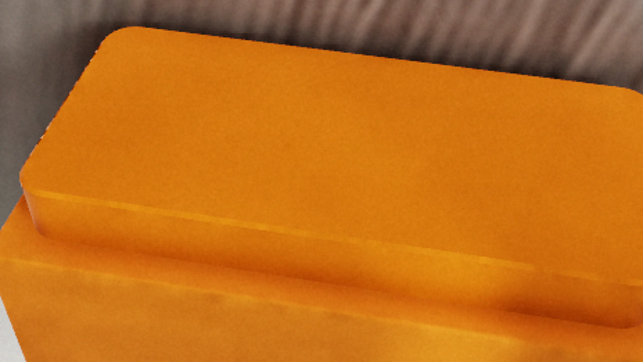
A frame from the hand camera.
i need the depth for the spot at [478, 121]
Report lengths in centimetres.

roughly 9.1 centimeters

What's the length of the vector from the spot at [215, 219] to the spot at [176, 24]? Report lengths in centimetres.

roughly 3.3 centimeters

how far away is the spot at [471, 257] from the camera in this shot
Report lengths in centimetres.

roughly 7.8 centimeters

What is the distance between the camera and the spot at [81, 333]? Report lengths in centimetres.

roughly 9.2 centimeters

